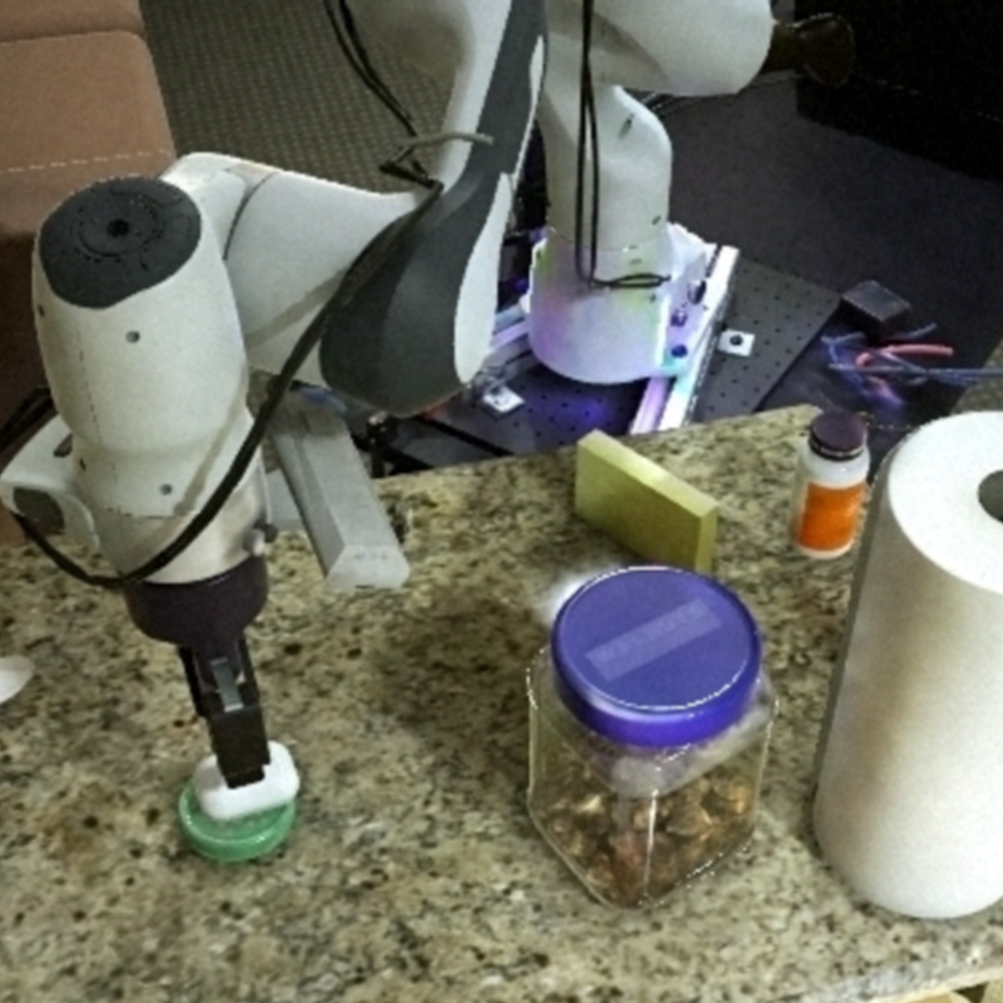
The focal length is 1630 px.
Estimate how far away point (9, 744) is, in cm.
103.2
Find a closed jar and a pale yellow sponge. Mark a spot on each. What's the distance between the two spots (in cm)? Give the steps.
Closed jar: at (597, 811), depth ~ 90.7 cm
Pale yellow sponge: at (680, 538), depth ~ 112.7 cm
Gap across the image ~ 17.5 cm
Depth gap = 112.7 - 90.7 = 22.0 cm
Straight-line distance = sqrt(gap across the image**2 + depth gap**2) = sqrt(17.5**2 + 22.0**2) = 28.1 cm
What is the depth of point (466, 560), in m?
1.158
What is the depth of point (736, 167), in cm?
192.8
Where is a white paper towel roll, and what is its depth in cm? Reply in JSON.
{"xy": [993, 702], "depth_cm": 82.2}
